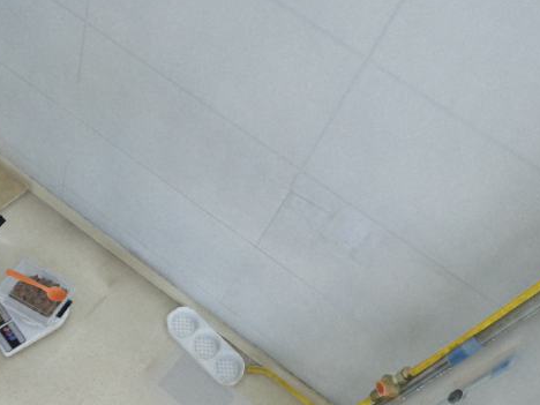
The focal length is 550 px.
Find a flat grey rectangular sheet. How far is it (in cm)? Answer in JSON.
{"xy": [197, 383], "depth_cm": 153.7}
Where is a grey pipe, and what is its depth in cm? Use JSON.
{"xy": [405, 390], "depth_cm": 116.8}
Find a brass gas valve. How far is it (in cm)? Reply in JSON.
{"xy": [382, 384], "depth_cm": 118.5}
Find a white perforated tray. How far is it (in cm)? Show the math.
Location: (181, 329)
Edges: (170, 312), (240, 379)
Size in pixels = sqrt((240 - 170)**2 + (379 - 312)**2) = 97 px
Physical size ~ 28.2 cm
Depth = focal length * physical size / size in pixels = 550 * 28.2 / 97 = 159.9 cm
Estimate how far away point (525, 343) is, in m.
1.02
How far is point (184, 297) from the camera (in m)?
1.66
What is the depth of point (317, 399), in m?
1.60
